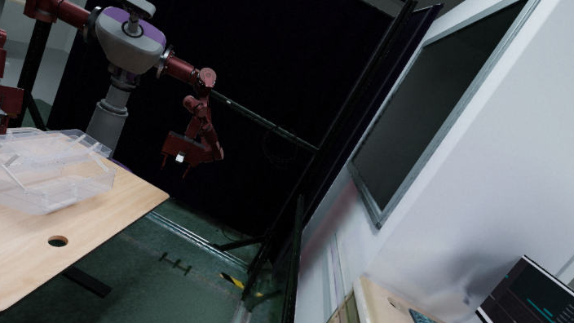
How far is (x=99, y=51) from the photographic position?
2.326m

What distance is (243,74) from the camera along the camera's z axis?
7.406ft

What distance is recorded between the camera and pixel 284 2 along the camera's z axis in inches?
84.21

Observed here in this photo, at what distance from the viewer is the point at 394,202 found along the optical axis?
1.394m

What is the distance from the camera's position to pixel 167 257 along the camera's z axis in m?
1.883

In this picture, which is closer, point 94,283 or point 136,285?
point 94,283

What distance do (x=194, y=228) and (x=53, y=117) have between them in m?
1.562

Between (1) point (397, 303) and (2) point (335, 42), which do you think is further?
(2) point (335, 42)

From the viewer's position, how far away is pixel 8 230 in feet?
2.583

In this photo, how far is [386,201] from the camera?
1.510 meters

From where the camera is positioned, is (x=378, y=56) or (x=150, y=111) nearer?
(x=378, y=56)

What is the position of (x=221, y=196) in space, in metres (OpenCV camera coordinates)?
(-0.542, 0.292, 2.443)

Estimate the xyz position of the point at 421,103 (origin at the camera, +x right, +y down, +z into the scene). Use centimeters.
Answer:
(79.5, -34.4, 179.7)

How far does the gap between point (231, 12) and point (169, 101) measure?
82.7 centimetres

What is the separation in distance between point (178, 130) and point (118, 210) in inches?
55.08

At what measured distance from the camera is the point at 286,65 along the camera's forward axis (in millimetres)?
2249

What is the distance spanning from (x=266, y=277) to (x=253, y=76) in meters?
1.523
